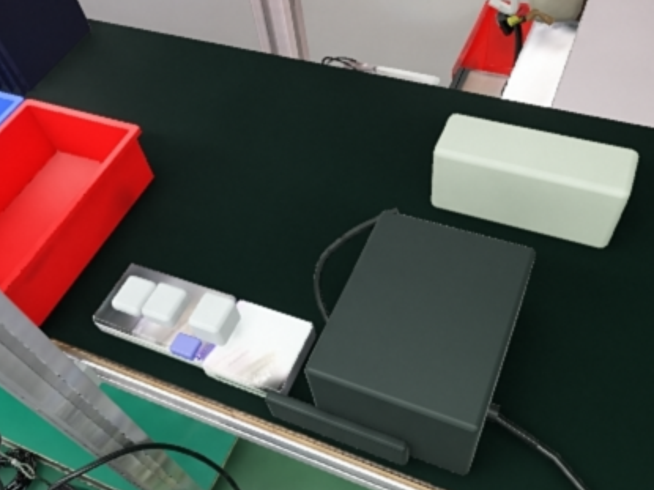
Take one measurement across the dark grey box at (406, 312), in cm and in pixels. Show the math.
Actual span ≈ 16.0 cm
Edges: (369, 453), (430, 222)
Apparent span = √((430 - 369)² + (453 - 222)²) = 239 px
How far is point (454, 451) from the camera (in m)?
0.368
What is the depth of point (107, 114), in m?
0.639
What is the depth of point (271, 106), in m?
0.623
